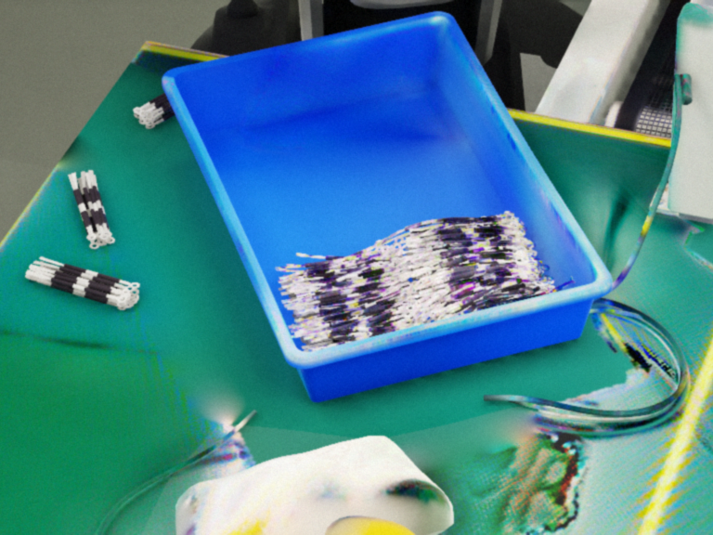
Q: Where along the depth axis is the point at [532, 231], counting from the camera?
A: 2.44 m
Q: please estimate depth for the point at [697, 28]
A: 2.31 m
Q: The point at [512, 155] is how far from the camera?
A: 2.47 m
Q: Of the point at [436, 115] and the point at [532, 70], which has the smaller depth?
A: the point at [436, 115]
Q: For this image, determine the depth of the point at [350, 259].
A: 2.41 m
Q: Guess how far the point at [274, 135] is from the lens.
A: 2.60 m
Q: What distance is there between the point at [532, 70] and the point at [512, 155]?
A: 0.99 m
